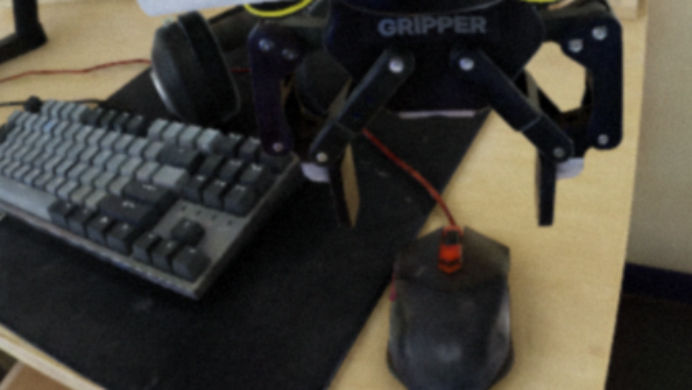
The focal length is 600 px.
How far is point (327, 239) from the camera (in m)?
0.390
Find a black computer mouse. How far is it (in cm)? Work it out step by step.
Position in the image: (436, 351)
Opposite edges: (389, 315), (511, 315)
Apparent span = 511 - 389 = 122 px
True span ≈ 6.3 cm
Depth = focal length × true span / apparent span = 600 × 6.3 / 122 = 31.0 cm
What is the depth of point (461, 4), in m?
0.180
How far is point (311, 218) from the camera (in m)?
0.407
